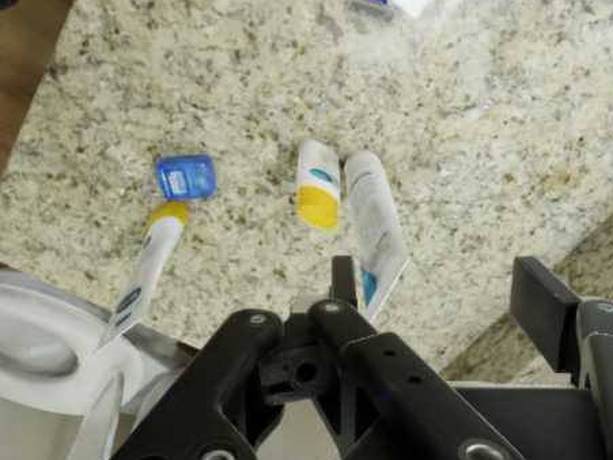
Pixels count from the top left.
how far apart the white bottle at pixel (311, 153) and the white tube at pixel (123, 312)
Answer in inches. 8.1 inches
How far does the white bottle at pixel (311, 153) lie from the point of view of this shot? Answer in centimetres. 42.9 centimetres
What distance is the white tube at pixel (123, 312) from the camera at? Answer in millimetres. 393 millimetres
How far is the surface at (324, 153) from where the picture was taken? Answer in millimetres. 439 millimetres
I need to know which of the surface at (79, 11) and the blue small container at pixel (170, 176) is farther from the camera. the blue small container at pixel (170, 176)
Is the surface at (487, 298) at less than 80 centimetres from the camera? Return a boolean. true
